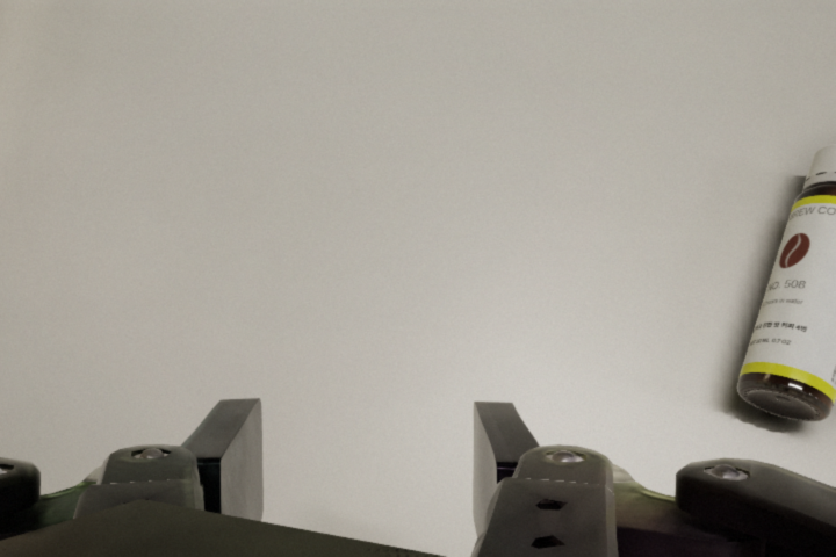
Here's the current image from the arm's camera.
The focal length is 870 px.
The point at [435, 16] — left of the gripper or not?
No

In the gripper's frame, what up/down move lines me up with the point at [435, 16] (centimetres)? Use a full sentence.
The up/down offset of the point at [435, 16] from the tool axis, in the tool frame, is 11.1 centimetres up.

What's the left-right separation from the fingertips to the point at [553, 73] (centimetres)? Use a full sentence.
The arm's lateral step to align the jaws with the point at [553, 73] is 6.0 centimetres to the right.

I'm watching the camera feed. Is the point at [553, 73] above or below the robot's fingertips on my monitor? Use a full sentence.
In the photo, the point at [553, 73] is above the robot's fingertips.

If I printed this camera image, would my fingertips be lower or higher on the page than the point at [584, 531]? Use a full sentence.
The fingertips are higher in the camera image.

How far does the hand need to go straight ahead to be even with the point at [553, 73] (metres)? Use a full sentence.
The point at [553, 73] lies ahead of the gripper tips, along the gripper axis, by 0.148 metres.

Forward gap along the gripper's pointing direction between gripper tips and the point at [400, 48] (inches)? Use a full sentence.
Along the gripper's pointing direction, the point at [400, 48] lies ahead of the fingertips by 6.4 inches.

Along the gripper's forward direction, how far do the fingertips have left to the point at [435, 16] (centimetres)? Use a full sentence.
Measured along the approach axis, the fingertips are short of the point at [435, 16] by 16.6 centimetres.

